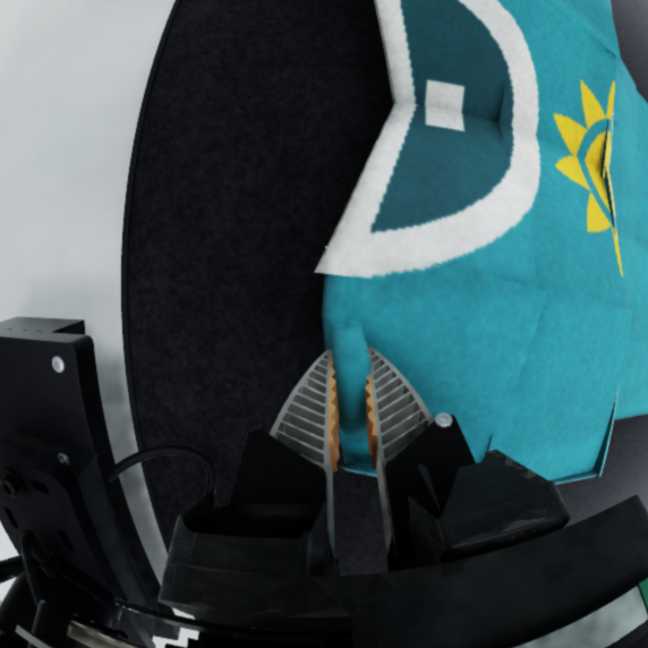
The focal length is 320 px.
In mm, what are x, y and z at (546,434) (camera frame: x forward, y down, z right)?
(105, 45, 90)

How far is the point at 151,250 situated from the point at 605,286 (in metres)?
0.212

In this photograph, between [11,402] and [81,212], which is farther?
[81,212]

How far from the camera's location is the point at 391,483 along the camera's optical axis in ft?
0.194

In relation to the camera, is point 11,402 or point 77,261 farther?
point 77,261

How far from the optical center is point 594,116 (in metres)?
0.098

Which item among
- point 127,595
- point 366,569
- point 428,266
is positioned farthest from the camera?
point 366,569

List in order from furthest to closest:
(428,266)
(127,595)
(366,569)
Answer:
1. (366,569)
2. (127,595)
3. (428,266)

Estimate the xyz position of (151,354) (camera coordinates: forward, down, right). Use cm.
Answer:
(15.1, 1.5, -9.0)

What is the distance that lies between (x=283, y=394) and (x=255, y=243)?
0.077 m

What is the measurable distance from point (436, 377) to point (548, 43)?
0.161m

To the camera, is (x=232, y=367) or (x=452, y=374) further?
(x=232, y=367)

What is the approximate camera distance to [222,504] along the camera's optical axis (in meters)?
0.174

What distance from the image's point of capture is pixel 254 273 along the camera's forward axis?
15.1 centimetres

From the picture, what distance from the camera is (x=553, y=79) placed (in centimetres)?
9.1

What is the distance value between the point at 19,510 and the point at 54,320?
11.6 centimetres

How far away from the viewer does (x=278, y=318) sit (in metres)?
0.156

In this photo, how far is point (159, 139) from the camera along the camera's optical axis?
0.131 m

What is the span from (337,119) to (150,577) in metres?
0.309

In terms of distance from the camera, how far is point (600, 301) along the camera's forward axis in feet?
0.333

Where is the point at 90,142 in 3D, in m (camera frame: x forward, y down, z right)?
(0.142, -0.113, -0.145)

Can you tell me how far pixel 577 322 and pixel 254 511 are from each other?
0.412 feet

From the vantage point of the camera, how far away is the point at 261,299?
0.504ft
